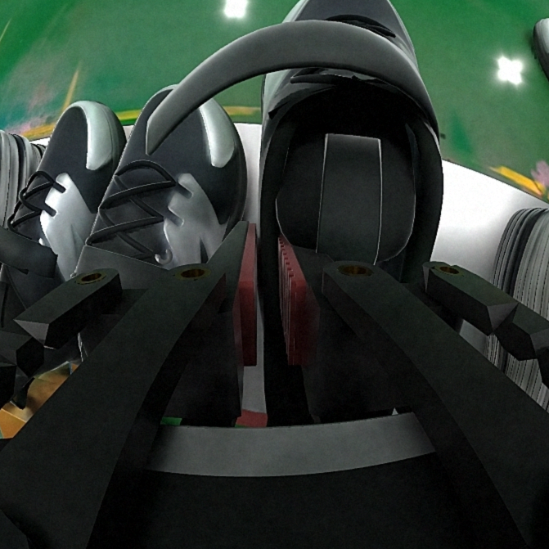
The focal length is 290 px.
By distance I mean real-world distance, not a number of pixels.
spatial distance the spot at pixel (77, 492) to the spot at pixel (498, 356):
273 mm.
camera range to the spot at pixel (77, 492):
10 mm.
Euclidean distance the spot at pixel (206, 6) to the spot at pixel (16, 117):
297 mm.
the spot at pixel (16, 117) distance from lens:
243 mm.
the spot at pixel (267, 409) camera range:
73 mm.
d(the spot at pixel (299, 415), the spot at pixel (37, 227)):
193 mm.
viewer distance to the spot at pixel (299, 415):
68 mm.
